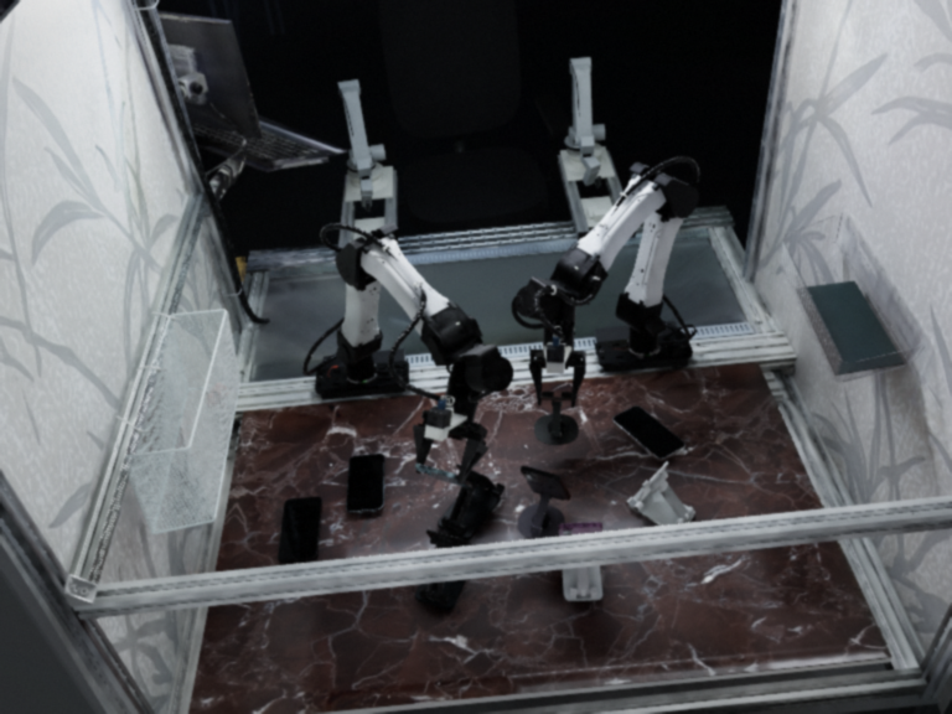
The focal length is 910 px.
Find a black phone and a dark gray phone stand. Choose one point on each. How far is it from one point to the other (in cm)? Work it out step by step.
Black phone: pixel (357, 501), depth: about 171.7 cm
Dark gray phone stand: pixel (547, 429), depth: about 172.4 cm
Gap across the image: about 38.2 cm
Depth gap = 172.4 - 171.7 = 0.7 cm
Total distance = sqrt(gap across the image^2 + depth gap^2) = sqrt(38.2^2 + 0.7^2) = 38.2 cm
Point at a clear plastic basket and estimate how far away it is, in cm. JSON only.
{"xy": [812, 259], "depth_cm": 166.0}
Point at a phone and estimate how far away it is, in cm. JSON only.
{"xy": [660, 449], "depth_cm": 176.3}
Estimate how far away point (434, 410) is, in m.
1.425
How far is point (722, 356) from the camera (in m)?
1.972
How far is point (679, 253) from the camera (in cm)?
228.1
